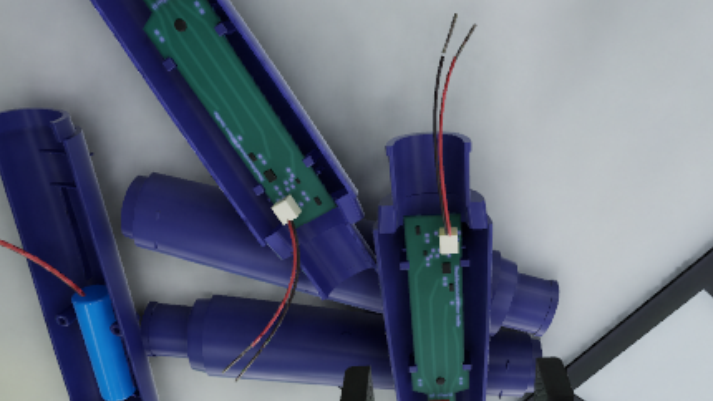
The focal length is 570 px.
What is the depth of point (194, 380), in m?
0.261
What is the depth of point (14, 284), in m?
0.235
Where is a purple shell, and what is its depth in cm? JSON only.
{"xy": [304, 194], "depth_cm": 19.1}
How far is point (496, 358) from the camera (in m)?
0.236
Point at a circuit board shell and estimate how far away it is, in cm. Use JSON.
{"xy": [446, 275], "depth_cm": 19.8}
